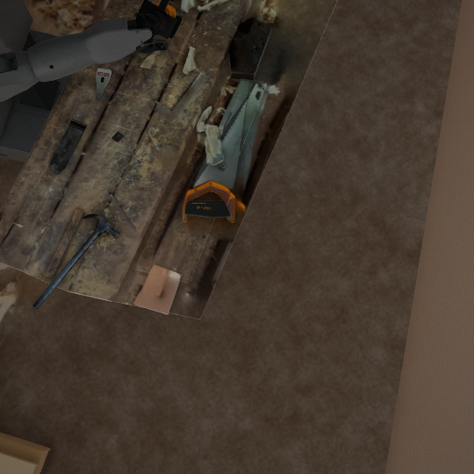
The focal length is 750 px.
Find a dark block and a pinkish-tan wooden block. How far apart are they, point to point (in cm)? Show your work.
Dark block: pixel (247, 46), depth ~ 242.2 cm
Pinkish-tan wooden block: pixel (148, 298), depth ~ 222.4 cm
Difference in the image plane ~ 83.6 cm
Depth difference = 242.2 - 222.4 = 19.8 cm
Straight-line distance = sqrt(difference in the image plane**2 + depth difference**2) = sqrt(83.6**2 + 19.8**2) = 85.9 cm
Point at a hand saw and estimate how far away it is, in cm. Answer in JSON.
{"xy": [224, 180], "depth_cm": 232.9}
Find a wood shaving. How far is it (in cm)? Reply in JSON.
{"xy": [212, 148], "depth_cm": 234.1}
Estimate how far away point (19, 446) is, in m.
2.772
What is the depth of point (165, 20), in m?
2.153
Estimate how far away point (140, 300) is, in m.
2.220
